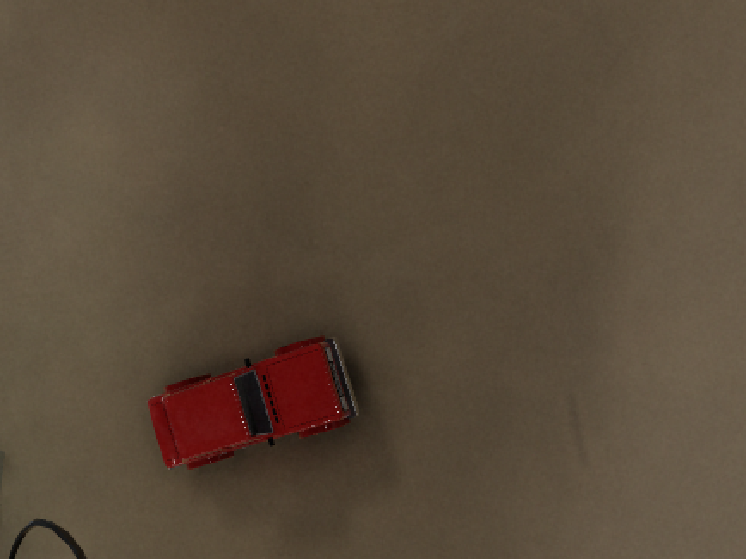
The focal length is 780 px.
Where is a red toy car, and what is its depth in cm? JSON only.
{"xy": [231, 405], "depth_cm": 38.1}
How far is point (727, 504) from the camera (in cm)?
33.6
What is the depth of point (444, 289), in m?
0.378
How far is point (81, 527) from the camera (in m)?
0.475
